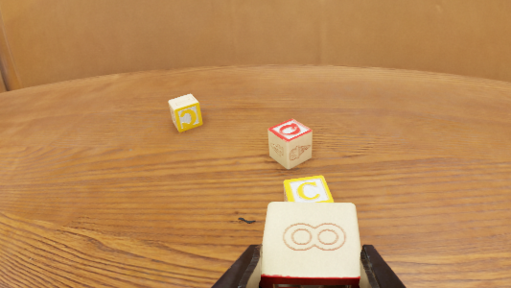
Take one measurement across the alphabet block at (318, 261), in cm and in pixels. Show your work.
Real span ≈ 2.8 cm
Opposite edges: (261, 261), (359, 261)
Span in pixels = 359 - 261 = 98 px
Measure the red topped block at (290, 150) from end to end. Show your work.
Real span ≈ 4.5 cm
Opposite edges: (289, 120), (292, 167)
Span in pixels = √((292 - 289)² + (167 - 120)²) = 47 px
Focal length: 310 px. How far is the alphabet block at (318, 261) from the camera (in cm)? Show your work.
Depth = focal length · real span / span in pixels = 310 · 2.8 / 98 = 8.9 cm
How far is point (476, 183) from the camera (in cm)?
25.2
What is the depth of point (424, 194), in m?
0.245
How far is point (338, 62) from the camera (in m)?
0.496
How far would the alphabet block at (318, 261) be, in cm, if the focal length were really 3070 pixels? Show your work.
Depth = focal length · real span / span in pixels = 3070 · 2.8 / 98 = 87.7 cm
